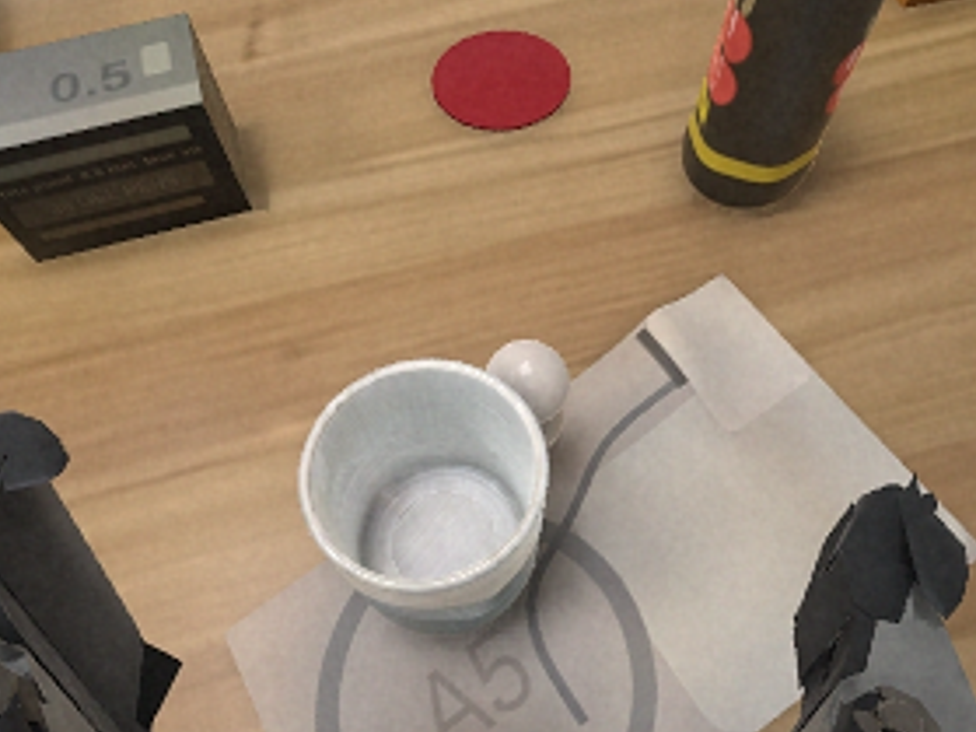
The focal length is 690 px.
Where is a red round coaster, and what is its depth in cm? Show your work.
Pixel: (512, 92)
Opposite edges: (431, 82), (570, 82)
Size in pixels = 570 - 431 = 139 px
Actual size ≈ 9.1 cm
Distance from the camera = focal length * actual size / size in pixels = 690 * 9.1 / 139 = 45.2 cm
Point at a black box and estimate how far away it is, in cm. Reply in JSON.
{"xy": [92, 141], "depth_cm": 35.6}
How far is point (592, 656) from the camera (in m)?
0.311
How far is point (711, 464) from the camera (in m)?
0.340
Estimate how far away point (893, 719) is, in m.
0.075
